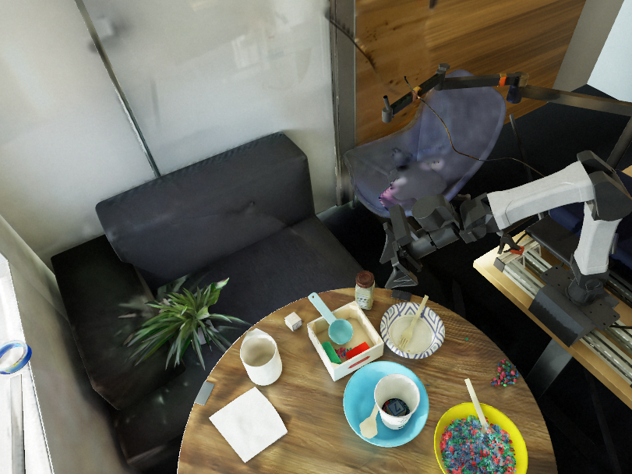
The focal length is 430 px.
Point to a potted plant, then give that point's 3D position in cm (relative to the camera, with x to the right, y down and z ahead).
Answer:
[195,317], at (-45.7, 31.1, 170.3)

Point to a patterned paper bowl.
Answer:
(402,315)

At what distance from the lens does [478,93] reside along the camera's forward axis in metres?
2.22

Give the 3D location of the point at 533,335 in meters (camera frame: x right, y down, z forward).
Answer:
(1.108, 0.501, 2.122)

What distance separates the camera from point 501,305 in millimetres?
2249

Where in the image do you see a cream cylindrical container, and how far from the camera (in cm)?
[270,366], 93.1 cm

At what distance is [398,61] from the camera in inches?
90.65

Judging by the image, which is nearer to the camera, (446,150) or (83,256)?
(83,256)

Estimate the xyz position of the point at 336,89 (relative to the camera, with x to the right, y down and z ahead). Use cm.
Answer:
(10.8, -74.2, 219.2)

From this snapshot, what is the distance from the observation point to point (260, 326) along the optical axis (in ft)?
3.60

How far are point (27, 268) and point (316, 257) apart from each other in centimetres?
115.0

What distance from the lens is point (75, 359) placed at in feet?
5.64

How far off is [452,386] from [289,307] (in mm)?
441

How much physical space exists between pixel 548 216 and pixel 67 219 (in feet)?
6.18

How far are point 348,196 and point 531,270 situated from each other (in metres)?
1.59

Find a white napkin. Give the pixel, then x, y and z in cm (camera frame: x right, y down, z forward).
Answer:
[254,414], at (-13.2, 38.7, 95.1)

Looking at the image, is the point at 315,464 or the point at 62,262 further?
the point at 62,262

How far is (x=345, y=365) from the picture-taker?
3.127 feet

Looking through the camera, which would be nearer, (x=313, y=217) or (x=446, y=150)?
(x=313, y=217)

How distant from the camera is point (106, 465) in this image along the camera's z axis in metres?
1.45

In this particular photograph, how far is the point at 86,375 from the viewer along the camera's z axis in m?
1.74
